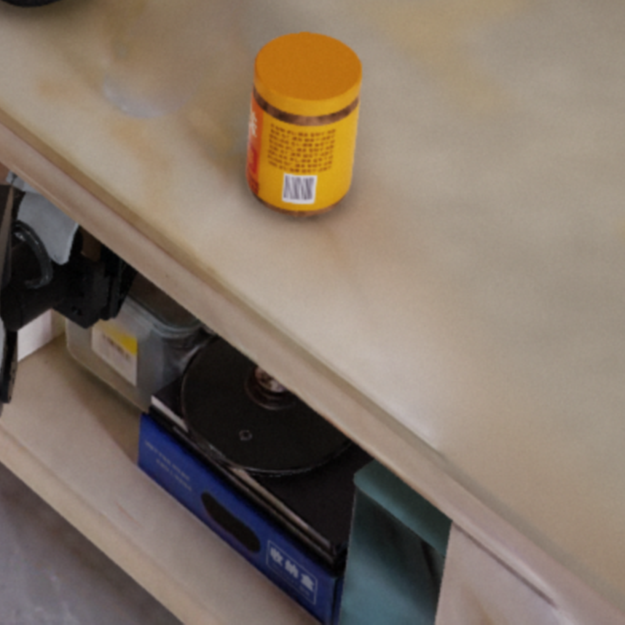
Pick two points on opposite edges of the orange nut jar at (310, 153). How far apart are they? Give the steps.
Physical size ≈ 7.6 cm
Opposite edges: (247, 147), (353, 157)
Apparent size = √((353 - 247)² + (157 - 147)²) = 106 px
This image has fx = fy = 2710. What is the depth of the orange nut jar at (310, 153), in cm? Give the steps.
Distance from the camera = focal length · physical size / apparent size = 2710 · 7.6 / 106 = 194.3 cm
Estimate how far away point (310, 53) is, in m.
1.903
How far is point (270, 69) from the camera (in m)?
1.889
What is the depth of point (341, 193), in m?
1.946
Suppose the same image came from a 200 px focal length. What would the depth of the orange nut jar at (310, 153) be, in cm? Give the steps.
Distance from the camera = focal length · physical size / apparent size = 200 · 7.6 / 106 = 14.3 cm
